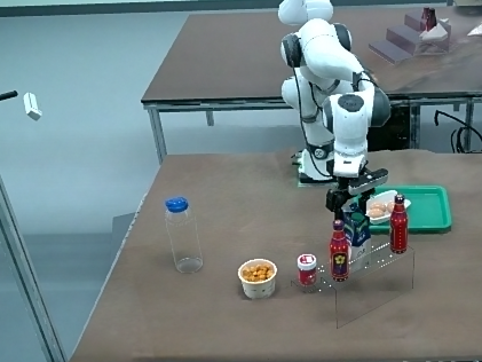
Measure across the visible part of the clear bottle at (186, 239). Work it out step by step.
Real span: about 8.4 cm
Opposite edges: (170, 242), (197, 238)
Span in pixels = sqrt((197 - 170)^2 + (242 - 238)^2) = 27 px
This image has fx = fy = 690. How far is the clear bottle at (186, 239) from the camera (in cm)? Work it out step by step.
Depth = focal length * real span / span in pixels = 690 * 8.4 / 27 = 214.7 cm
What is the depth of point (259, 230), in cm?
238.4
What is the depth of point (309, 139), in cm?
253.6
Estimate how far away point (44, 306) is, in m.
1.81
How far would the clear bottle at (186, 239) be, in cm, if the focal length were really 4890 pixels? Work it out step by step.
Depth = focal length * real span / span in pixels = 4890 * 8.4 / 27 = 1521.3 cm
